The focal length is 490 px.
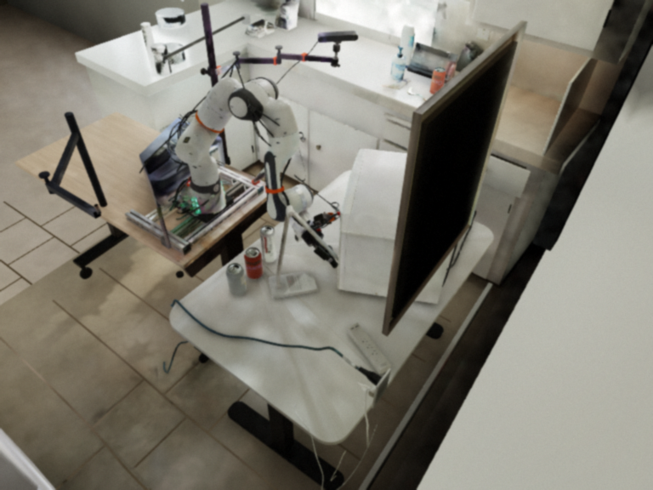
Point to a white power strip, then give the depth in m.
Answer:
(377, 361), 1.603 m

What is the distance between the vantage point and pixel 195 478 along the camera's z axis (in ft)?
6.810

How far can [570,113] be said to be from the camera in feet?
7.714

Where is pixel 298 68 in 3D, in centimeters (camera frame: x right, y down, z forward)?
(-16.6, -102.9, 284.2)

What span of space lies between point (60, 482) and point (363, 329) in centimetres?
146.9

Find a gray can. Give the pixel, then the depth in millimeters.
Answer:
(241,288), 1803 millimeters

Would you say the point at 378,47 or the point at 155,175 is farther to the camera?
the point at 378,47

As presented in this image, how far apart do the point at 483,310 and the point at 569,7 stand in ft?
5.073

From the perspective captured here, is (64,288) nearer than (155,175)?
No

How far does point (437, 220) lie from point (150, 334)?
6.536 ft

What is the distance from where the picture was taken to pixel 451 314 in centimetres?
273.3

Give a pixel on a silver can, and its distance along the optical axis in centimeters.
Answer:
(269, 244), 188.4 centimeters

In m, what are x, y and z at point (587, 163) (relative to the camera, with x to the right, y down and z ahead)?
(1.427, -0.443, 2.658)

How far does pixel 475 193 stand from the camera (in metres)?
1.299

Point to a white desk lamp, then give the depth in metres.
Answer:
(289, 288), 1.840 metres

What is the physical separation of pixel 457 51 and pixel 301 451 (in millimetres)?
2267

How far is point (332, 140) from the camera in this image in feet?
9.853

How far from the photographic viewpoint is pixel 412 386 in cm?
240.6

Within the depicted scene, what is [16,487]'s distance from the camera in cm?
99.3

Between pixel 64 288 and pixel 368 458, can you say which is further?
pixel 64 288

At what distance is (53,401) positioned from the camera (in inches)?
91.02
